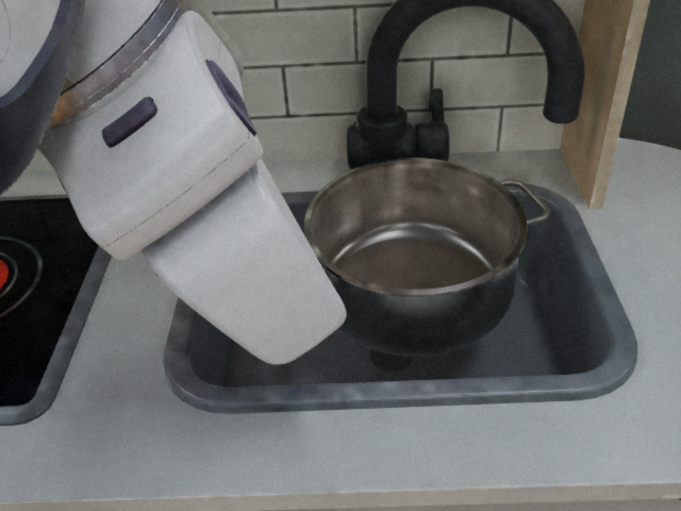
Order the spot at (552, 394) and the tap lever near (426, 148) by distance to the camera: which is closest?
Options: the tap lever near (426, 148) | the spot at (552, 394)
the spot at (552, 394)
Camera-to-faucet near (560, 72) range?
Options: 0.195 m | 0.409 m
0.409 m
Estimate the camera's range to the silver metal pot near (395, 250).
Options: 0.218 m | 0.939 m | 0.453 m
0.453 m
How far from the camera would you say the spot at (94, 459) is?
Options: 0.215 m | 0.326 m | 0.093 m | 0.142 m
0.326 m
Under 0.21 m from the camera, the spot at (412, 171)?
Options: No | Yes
No
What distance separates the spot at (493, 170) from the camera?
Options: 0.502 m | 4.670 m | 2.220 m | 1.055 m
0.502 m
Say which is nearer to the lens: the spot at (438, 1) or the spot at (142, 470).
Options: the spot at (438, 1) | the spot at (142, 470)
the spot at (142, 470)
